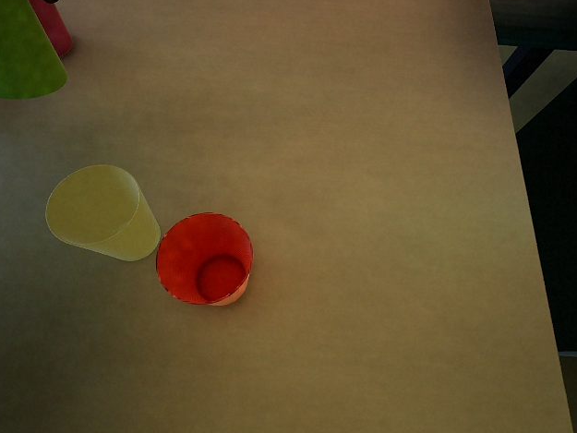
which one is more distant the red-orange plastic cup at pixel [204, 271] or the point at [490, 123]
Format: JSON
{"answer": "point at [490, 123]"}
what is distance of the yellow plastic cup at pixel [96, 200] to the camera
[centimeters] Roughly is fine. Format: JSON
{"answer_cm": 30}
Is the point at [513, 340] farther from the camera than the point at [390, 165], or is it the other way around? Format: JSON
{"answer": "point at [390, 165]"}
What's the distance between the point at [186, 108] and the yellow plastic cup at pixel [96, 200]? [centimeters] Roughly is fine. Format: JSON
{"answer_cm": 18}
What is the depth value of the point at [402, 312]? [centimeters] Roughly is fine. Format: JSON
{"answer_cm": 31}
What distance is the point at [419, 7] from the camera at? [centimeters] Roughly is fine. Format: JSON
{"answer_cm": 51}
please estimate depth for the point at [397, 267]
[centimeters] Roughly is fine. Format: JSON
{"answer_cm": 33}
